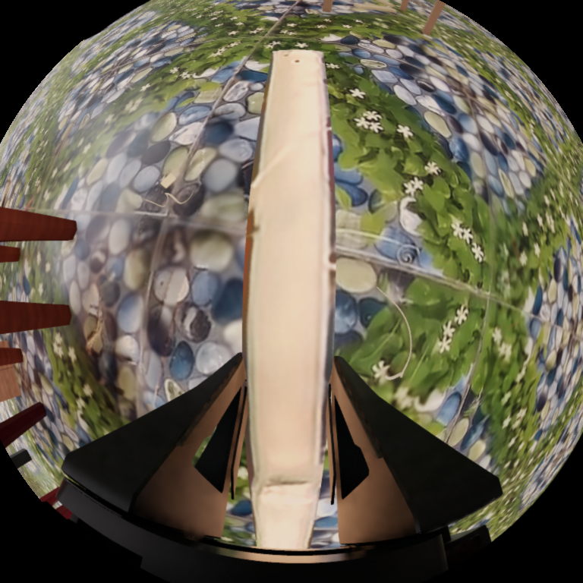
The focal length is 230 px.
Operator: Project the fingertip-to-red stand at (x=64, y=229) vector onto the approach axis: how long is it? Round it.
Robot: 5 inches
Operator: Find the left/right offset of the red stand at (x=64, y=229) relative to the tips of the gripper. Round it.
Robot: left 13 inches
Operator: gripper cam: up or down to line up with the red stand at (x=64, y=229)?
Robot: up
